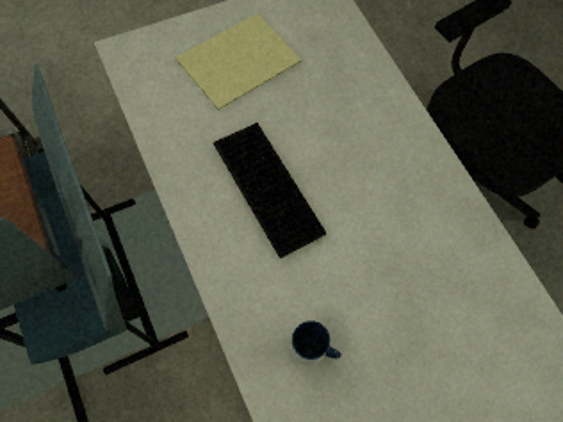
Work out how far the spot at pixel x=369, y=346 is from the computer keyboard at pixel x=261, y=175. Use metres. No need to be exact. Digits only.
=> 0.5
Is it the spot at pixel x=81, y=406 or the spot at pixel x=273, y=237 that's farther from the camera?
=> spot at pixel x=81, y=406
Please give distance of the mug at pixel x=307, y=339 from the spot at pixel x=81, y=406. Use metres. No need to be exact. Digits only.
=> 1.0
Length of the straight line joining the spot at pixel x=161, y=175 and the spot at pixel x=8, y=143 (metres)? No need to be exact. Digits only.
=> 0.4
Give me the direct distance from the spot at pixel x=278, y=75 to the spot at pixel x=273, y=237. Use metres. No need to be exact. Digits only.
=> 0.5
